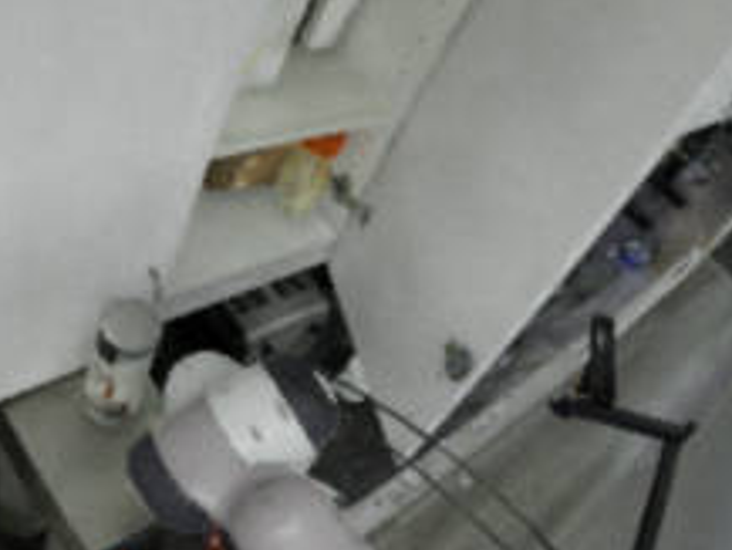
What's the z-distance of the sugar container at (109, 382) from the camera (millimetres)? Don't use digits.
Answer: eight hundred ninety-seven millimetres
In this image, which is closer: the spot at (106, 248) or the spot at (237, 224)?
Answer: the spot at (106, 248)
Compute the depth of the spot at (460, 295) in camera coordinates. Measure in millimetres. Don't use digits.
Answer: nine hundred eighty-two millimetres
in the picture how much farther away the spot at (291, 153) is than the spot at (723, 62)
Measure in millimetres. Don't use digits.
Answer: five hundred ninety-six millimetres
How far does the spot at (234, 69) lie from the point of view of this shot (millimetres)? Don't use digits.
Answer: seven hundred fifty-three millimetres
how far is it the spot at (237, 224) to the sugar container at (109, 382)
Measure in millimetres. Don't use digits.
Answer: four hundred one millimetres
